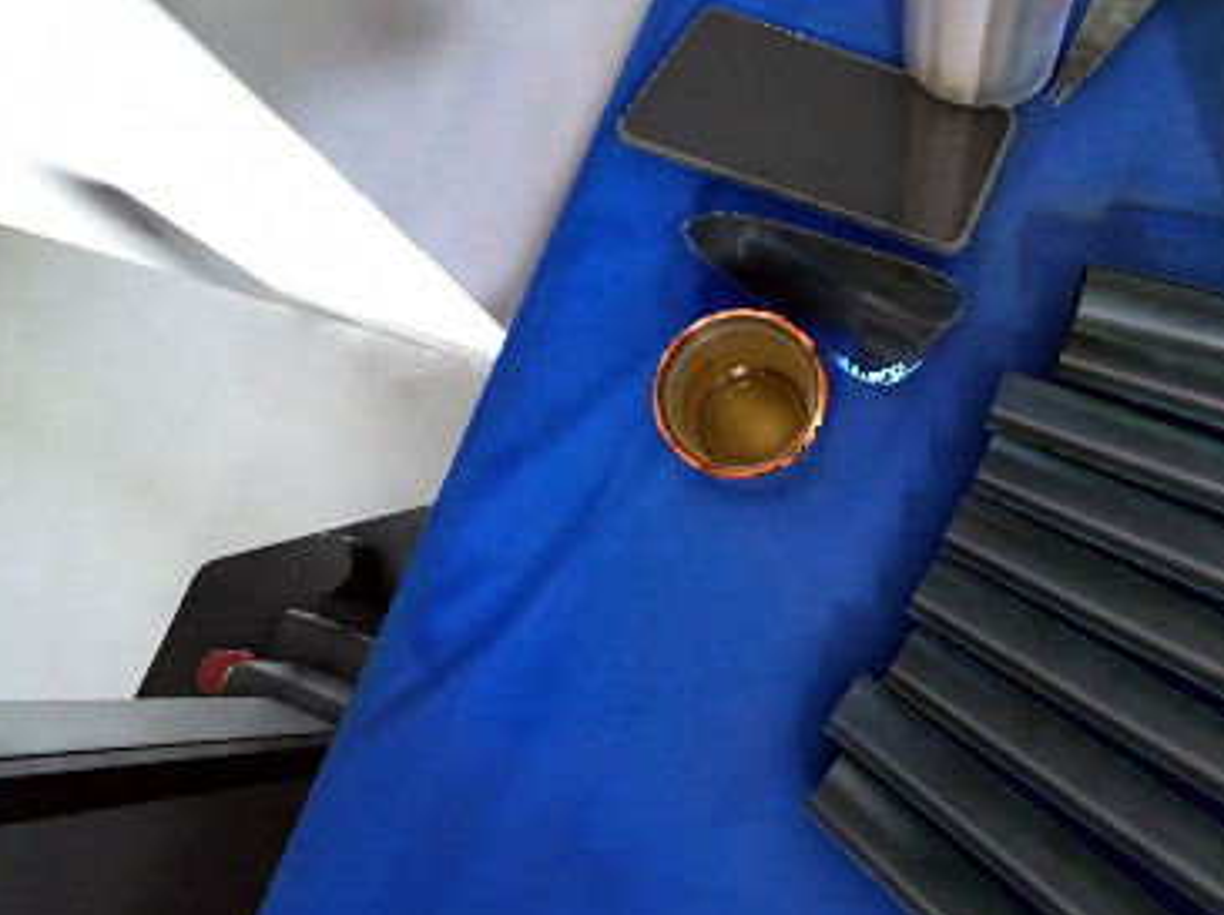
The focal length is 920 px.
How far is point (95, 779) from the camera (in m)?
0.45
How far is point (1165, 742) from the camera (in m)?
0.29
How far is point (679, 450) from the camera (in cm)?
32.8
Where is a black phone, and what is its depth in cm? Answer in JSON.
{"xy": [843, 169], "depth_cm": 40.4}
